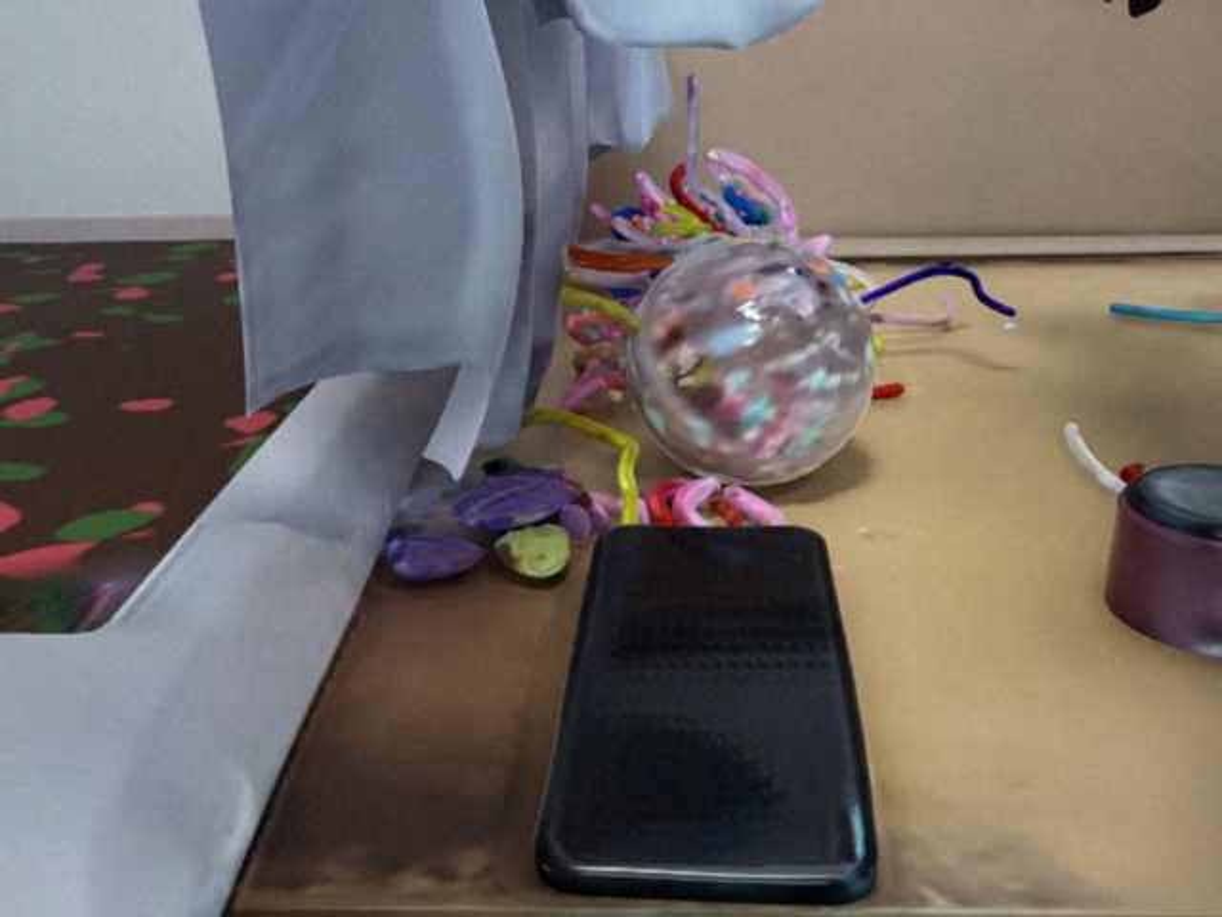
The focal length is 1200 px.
Compute the norm of the vector from the purple leaf near <518, 493> to the clear ball near <724, 388>.
89 millimetres
What is the depth value of the clear ball?
462 millimetres
What's the clear ball's width?
101 millimetres
